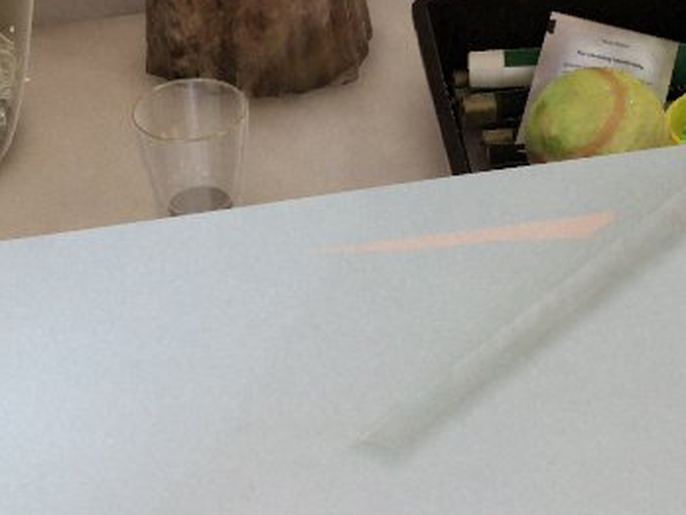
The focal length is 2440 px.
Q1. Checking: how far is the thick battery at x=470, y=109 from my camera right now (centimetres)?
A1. approximately 113.9 cm

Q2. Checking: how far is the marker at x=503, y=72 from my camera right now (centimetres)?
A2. approximately 114.2 cm

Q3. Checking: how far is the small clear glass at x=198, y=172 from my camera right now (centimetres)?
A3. approximately 105.1 cm

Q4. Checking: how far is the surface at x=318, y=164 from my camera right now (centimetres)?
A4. approximately 113.3 cm

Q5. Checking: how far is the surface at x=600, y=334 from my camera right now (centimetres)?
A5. approximately 77.7 cm

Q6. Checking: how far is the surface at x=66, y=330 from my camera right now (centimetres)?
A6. approximately 83.4 cm

